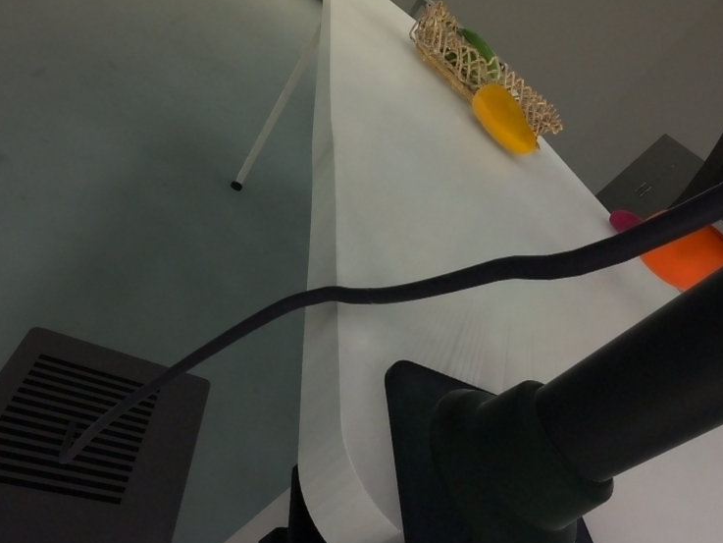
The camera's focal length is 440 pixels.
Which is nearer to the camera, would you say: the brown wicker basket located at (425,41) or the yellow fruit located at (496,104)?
yellow fruit
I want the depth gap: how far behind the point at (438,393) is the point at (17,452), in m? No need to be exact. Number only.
0.20
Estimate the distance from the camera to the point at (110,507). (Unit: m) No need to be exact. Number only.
0.35
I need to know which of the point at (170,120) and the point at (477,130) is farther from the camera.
point at (170,120)
